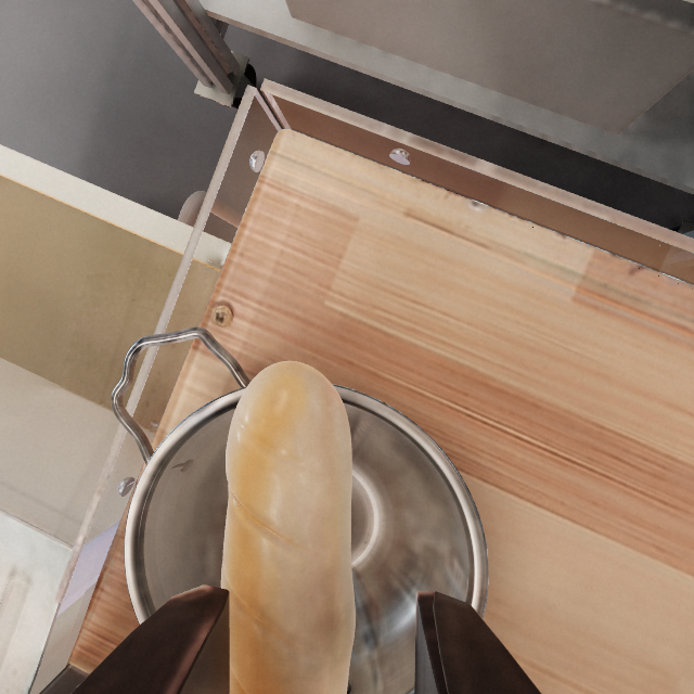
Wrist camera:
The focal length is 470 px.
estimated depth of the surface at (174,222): 23.5cm
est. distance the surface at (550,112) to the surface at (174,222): 39.2cm
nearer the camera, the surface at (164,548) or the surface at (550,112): the surface at (164,548)
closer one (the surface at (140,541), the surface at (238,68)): the surface at (140,541)
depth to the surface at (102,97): 70.1cm
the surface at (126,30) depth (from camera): 69.2cm
